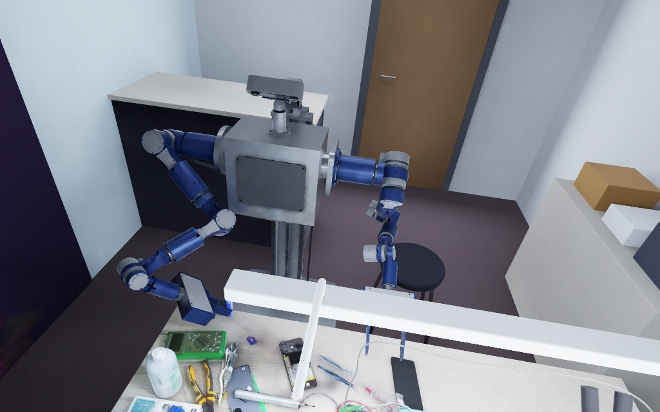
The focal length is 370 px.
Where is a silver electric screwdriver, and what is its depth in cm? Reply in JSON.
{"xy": [282, 401], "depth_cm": 96.6}
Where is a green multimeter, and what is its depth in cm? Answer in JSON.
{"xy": [207, 343], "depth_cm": 107.2}
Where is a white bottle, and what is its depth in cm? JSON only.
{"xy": [163, 372], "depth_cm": 90.2}
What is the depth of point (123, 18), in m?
2.139
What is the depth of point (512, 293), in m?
2.429
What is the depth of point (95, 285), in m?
2.179
